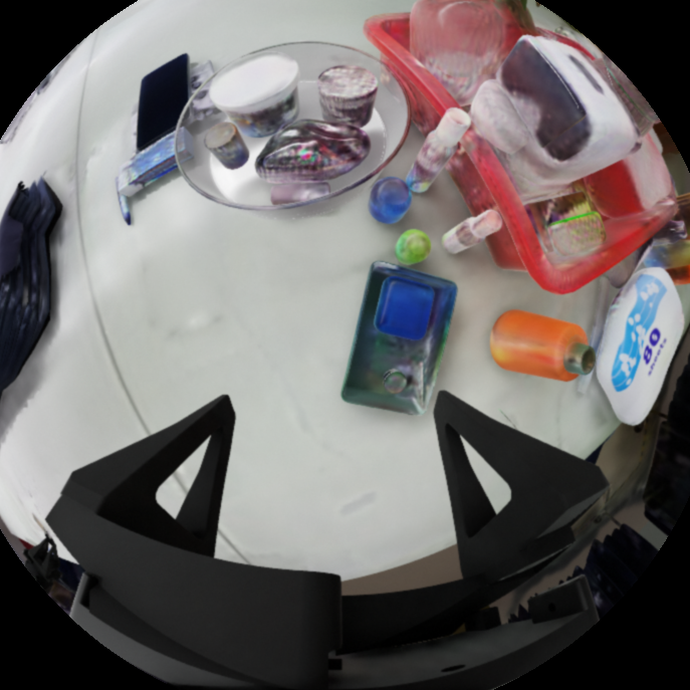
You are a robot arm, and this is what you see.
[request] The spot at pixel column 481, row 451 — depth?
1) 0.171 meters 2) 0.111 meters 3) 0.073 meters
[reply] 3
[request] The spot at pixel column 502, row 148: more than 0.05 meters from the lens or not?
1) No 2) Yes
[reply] 2
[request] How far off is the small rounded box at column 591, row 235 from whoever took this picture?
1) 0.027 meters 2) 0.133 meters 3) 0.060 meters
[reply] 2
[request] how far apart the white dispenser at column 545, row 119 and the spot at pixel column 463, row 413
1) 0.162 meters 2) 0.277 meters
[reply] 1
